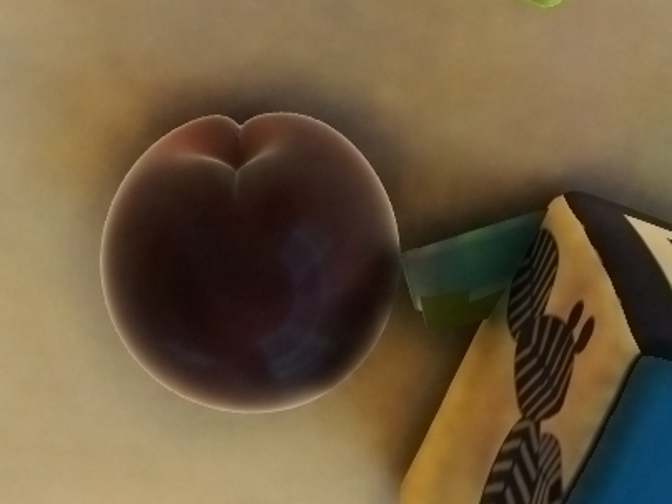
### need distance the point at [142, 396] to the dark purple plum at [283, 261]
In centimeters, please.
7.9 cm

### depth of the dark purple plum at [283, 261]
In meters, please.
0.293 m

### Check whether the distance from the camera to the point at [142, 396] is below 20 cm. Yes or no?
No

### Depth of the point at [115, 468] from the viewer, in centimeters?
36.5 cm

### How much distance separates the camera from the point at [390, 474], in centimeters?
36.8 cm

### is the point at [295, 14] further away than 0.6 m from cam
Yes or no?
No

